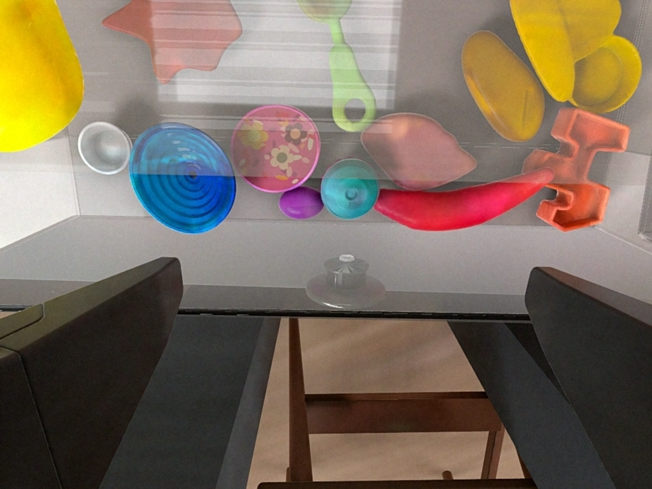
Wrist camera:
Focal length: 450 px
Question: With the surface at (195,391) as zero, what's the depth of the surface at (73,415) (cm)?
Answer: -42.0

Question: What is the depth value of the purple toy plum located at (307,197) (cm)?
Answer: 24.5

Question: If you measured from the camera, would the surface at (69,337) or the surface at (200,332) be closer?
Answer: surface at (69,337)

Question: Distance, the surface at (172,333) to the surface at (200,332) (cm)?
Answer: 3.7

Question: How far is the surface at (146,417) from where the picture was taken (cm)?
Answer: 44.9

